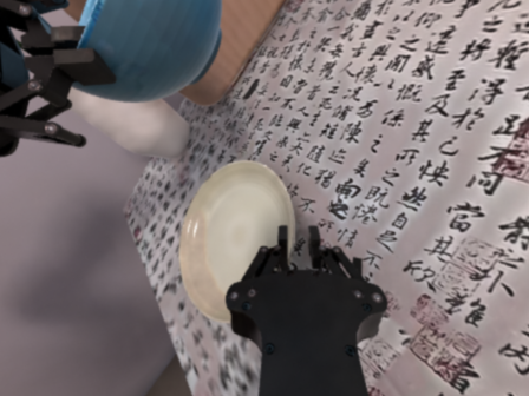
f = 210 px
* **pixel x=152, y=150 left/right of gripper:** left
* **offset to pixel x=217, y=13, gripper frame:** left by 6.0 cm, up by 15.8 cm, forward by 4.3 cm
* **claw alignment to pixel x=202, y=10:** left by 6.3 cm, up by 15.5 cm
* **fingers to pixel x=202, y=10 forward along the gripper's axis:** 2.2 cm
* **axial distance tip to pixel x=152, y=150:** 23.7 cm
